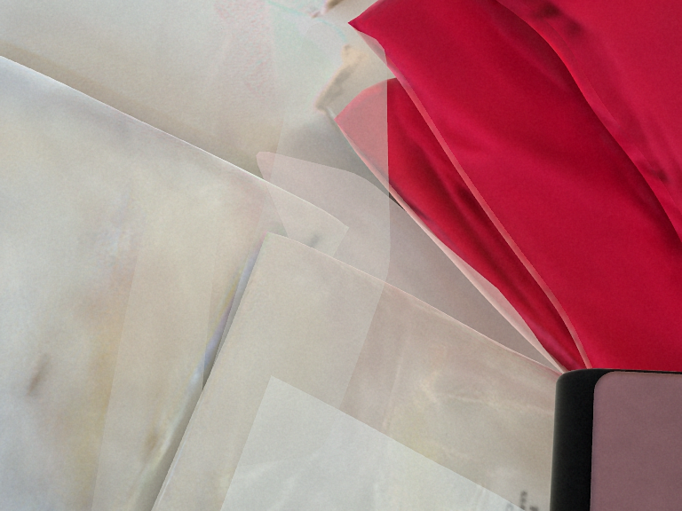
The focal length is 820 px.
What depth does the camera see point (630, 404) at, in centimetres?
10.6 cm.
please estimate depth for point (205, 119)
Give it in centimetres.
37.9 cm.
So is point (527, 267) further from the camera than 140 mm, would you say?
Yes.
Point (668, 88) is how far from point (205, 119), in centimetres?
20.3 cm.
